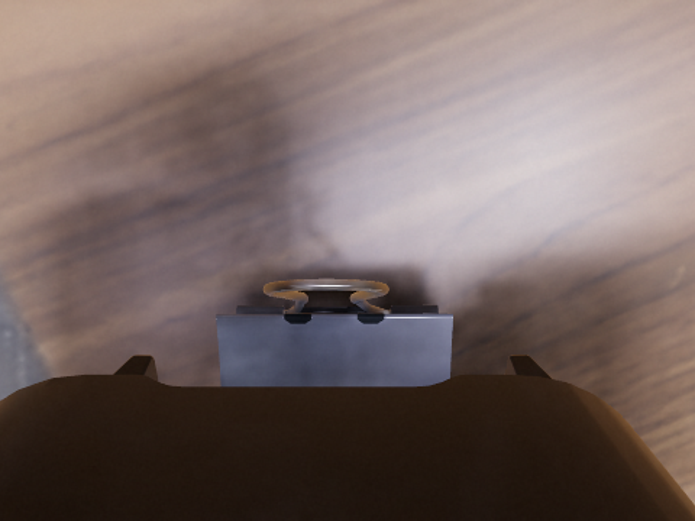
**Question:** Kindly provide the distance between the surface at 148,322 and the surface at 217,45.
(a) 0.072 m (b) 0.126 m (c) 0.223 m
**Answer:** a

**Question:** How far away does the surface at 598,164 sit from the point where this was shot?
(a) 0.114 m (b) 0.185 m
**Answer:** b

**Question:** Given 0.4 m, is the surface at 148,322 nearer the camera than that?
(a) Yes (b) No
**Answer:** a

**Question:** What is the distance between the camera and the surface at 106,365?
(a) 0.198 m (b) 1.692 m (c) 0.827 m (d) 0.405 m
**Answer:** a

